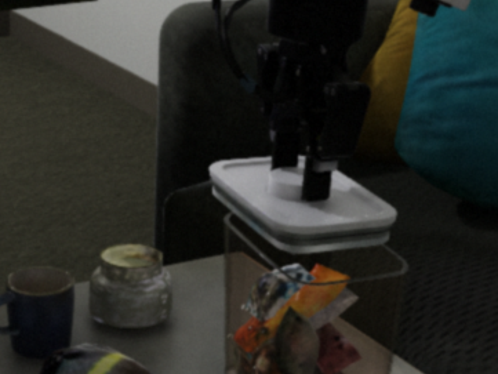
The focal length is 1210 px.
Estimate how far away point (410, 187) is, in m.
1.586
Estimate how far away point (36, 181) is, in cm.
280.3
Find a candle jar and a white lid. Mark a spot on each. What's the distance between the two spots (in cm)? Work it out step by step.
Candle jar: pixel (123, 294), depth ≈ 112.2 cm
White lid: pixel (301, 225), depth ≈ 89.0 cm
Offset in the image plane ≈ 16.8 cm
Depth offset = 112.2 - 89.0 = 23.2 cm
Straight-line distance = √(offset in the image plane² + depth offset²) = √(16.8² + 23.2²) = 28.6 cm
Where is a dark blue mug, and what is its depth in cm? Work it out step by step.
Pixel: (28, 296)
Edge pixels: (29, 268), (29, 357)
Apparent span = 357 - 268 = 89 px
Actual span ≈ 8.2 cm
Depth = focal length × actual span / apparent span = 1210 × 8.2 / 89 = 111.5 cm
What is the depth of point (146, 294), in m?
1.126
